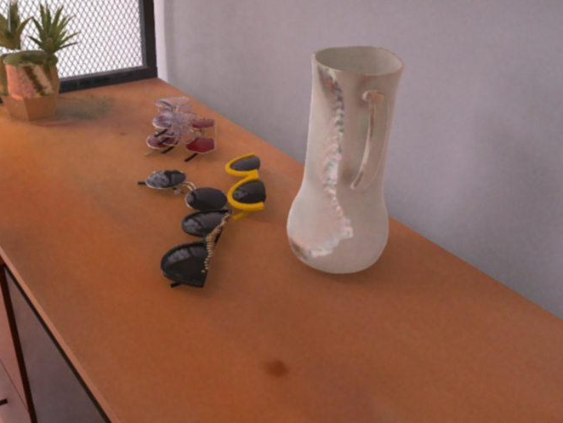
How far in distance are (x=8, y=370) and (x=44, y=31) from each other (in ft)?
1.548

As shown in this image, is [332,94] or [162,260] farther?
[162,260]

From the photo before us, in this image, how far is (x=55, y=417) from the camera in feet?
2.184

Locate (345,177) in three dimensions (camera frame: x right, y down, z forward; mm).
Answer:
(60, -31, 564)

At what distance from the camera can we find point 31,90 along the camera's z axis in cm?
88.3

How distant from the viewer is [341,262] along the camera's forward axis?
1.958 feet

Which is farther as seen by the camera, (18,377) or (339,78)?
(18,377)

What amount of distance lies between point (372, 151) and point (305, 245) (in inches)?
5.06

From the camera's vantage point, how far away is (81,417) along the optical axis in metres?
0.560

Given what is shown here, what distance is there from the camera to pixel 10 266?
621 mm

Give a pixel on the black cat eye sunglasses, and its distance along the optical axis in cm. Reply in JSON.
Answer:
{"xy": [187, 256], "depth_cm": 60.6}

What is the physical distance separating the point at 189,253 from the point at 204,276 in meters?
0.041

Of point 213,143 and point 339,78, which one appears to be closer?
point 339,78

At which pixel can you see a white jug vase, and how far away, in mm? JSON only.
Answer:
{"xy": [361, 112], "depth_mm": 532}

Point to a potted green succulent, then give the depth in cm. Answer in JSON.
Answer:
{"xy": [38, 94], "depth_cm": 89.1}

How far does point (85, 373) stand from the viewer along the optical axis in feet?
1.620

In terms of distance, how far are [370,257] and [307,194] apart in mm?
89

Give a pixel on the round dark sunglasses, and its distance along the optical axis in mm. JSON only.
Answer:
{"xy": [201, 194], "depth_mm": 721}

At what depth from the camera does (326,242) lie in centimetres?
58.9

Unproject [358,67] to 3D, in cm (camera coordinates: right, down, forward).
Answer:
(7.5, -14.0, 59.2)

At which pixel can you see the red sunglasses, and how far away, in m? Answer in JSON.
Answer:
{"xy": [205, 123], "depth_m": 0.904}

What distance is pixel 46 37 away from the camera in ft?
2.908

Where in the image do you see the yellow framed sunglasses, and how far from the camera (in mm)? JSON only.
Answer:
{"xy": [248, 196], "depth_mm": 712}
